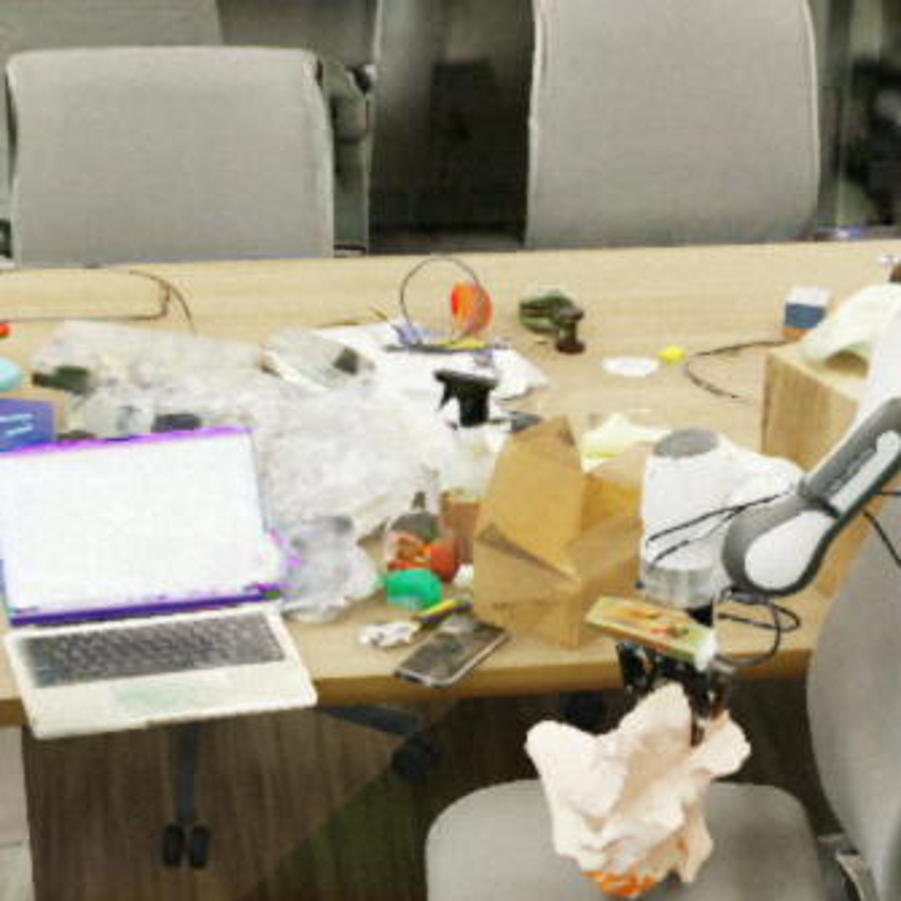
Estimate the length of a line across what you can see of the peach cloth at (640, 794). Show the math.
Physical size ≈ 20.4 cm
Opposite edges: (554, 819), (739, 767)
Apparent size = sqrt((739 - 554)^2 + (819 - 767)^2) = 192 px
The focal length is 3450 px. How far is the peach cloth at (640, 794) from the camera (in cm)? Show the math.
Distance from the camera = focal length * physical size / apparent size = 3450 * 20.4 / 192 = 366.6 cm
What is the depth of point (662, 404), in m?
4.517
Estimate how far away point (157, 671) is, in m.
3.783
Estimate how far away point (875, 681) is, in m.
3.661
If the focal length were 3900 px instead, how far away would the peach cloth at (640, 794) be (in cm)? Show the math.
Distance from the camera = focal length * physical size / apparent size = 3900 * 20.4 / 192 = 414.4 cm
